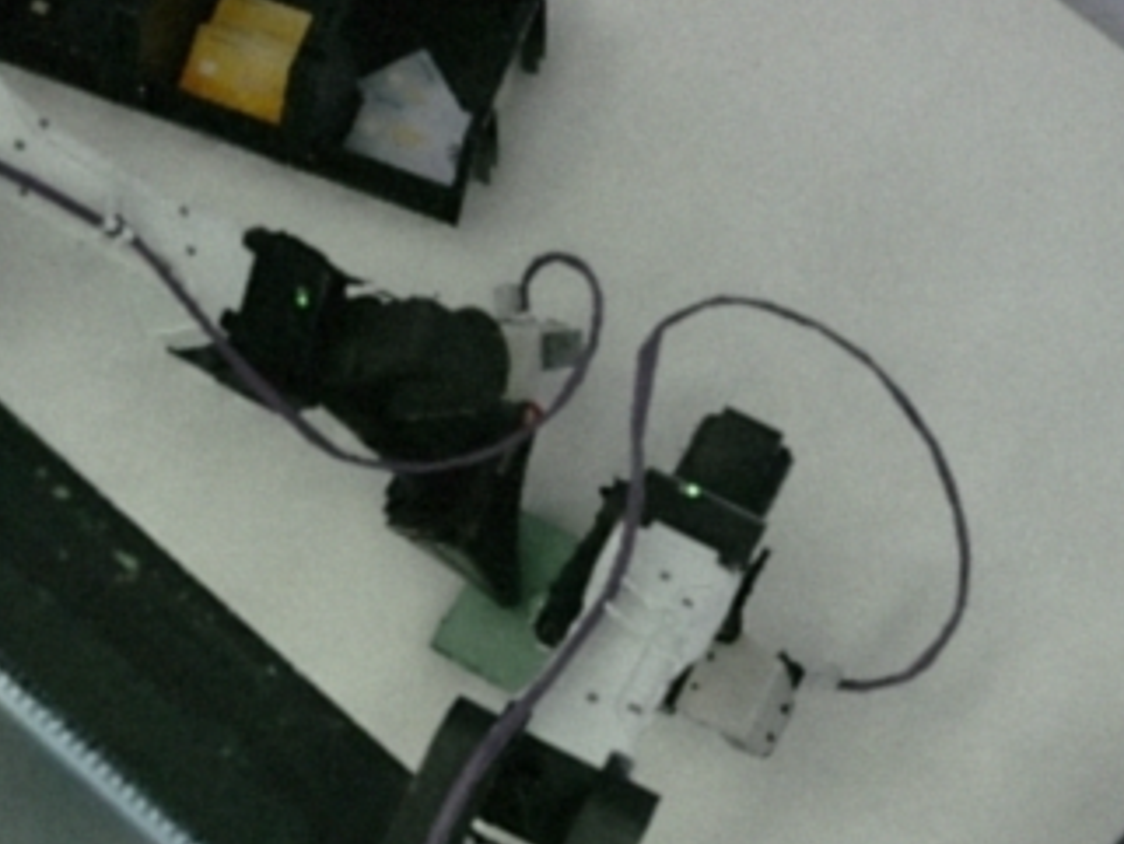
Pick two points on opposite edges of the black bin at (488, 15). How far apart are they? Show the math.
True span ≈ 13.1 cm
Edges: (326, 26), (510, 93)
Span in pixels = sqrt((510 - 326)^2 + (93 - 26)^2) = 196 px
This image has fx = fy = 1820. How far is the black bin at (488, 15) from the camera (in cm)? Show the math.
Distance = focal length * true span / span in pixels = 1820 * 13.1 / 196 = 121.6 cm
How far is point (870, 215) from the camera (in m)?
1.245
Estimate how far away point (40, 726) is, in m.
1.146
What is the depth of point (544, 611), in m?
1.054
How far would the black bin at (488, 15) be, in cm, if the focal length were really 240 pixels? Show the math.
Distance = focal length * true span / span in pixels = 240 * 13.1 / 196 = 16.0 cm
